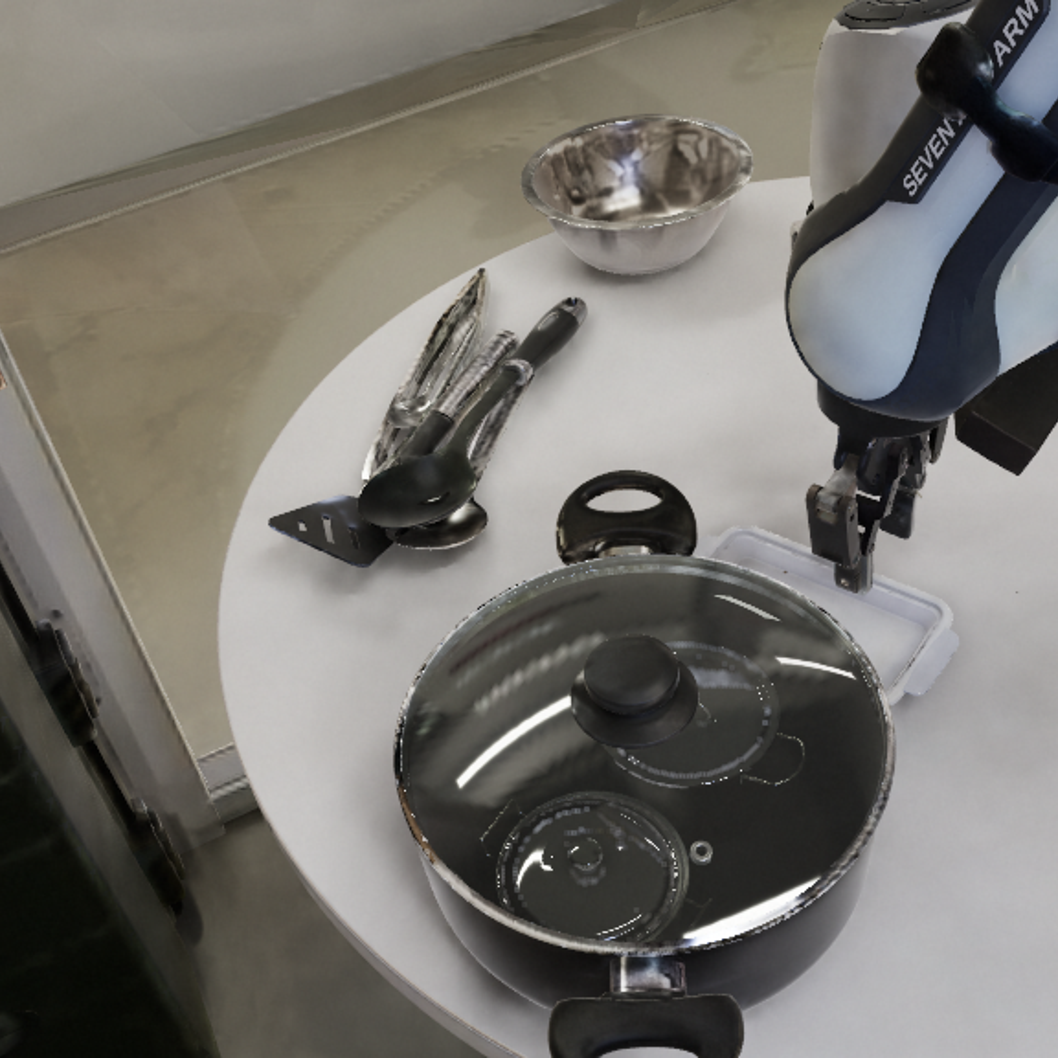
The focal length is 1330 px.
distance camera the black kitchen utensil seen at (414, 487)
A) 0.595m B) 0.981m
B) 0.981m

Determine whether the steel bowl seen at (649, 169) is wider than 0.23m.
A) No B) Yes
A) No

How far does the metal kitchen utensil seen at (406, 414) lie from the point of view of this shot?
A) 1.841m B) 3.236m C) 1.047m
C) 1.047m

